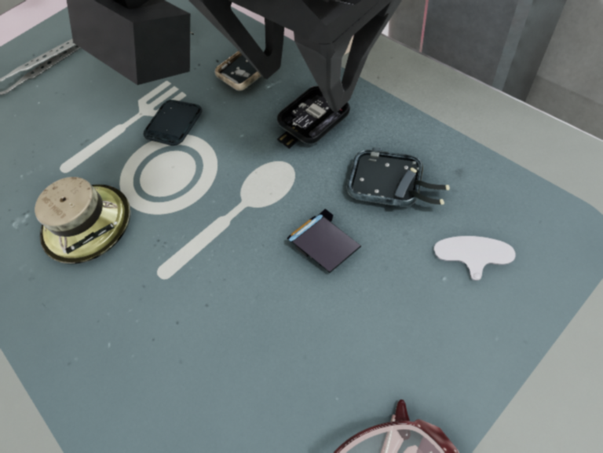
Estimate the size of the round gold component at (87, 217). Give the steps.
Physical span ≈ 5.8 cm
Edge pixels: (40, 226), (130, 209)
Span in the image = √((130 − 40)² + (226 − 209)²) = 92 px
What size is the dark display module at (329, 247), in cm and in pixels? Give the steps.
Physical span ≈ 3.3 cm
Edge pixels: (306, 222), (342, 262)
Span in the image = √((342 − 306)² + (262 − 222)²) = 54 px
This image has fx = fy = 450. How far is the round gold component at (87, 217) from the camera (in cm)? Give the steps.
Distance from the camera = focal length × physical span ÷ span in the image = 450 × 5.8 ÷ 92 = 28.4 cm
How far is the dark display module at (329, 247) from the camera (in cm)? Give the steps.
Distance from the camera = focal length × physical span ÷ span in the image = 450 × 3.3 ÷ 54 = 27.5 cm
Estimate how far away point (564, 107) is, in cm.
66.0
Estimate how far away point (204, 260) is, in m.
0.273
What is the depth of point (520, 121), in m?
0.300
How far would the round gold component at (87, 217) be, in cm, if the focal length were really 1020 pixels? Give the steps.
Distance from the camera = focal length × physical span ÷ span in the image = 1020 × 5.8 ÷ 92 = 64.3 cm
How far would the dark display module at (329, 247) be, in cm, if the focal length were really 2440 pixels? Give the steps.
Distance from the camera = focal length × physical span ÷ span in the image = 2440 × 3.3 ÷ 54 = 149.1 cm
